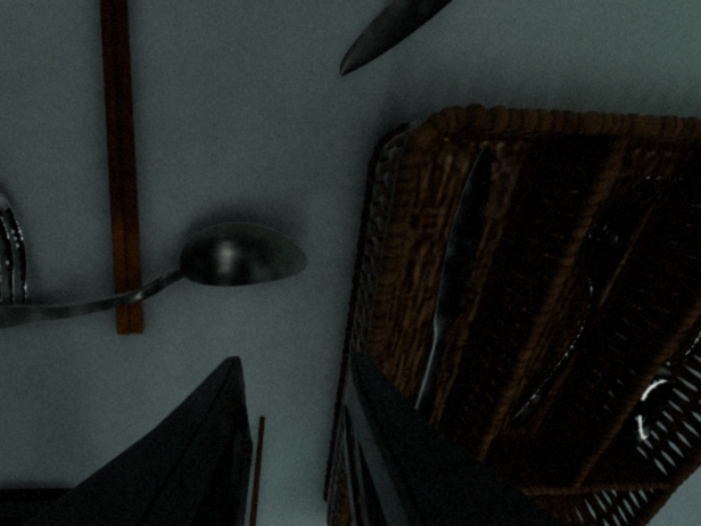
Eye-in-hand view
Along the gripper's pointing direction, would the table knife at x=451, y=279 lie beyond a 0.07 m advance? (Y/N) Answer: Y
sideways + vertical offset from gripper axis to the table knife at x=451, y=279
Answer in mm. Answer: Right by 87 mm, then down by 44 mm
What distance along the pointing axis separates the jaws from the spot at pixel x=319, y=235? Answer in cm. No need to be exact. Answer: 12 cm
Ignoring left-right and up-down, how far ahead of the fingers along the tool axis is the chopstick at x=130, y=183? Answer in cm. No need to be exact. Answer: 11 cm
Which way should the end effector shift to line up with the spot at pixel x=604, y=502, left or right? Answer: Right
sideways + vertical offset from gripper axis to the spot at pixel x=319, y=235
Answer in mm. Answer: Right by 13 mm, then down by 17 mm
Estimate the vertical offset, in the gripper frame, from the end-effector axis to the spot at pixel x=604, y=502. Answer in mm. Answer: Down by 263 mm
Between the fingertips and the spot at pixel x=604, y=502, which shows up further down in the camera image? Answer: The spot at pixel x=604, y=502
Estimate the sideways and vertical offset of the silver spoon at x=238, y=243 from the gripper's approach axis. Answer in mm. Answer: Left by 30 mm, then down by 19 mm
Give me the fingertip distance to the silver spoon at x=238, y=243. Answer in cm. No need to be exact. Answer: 12 cm
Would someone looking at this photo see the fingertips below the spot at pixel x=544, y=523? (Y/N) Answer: N
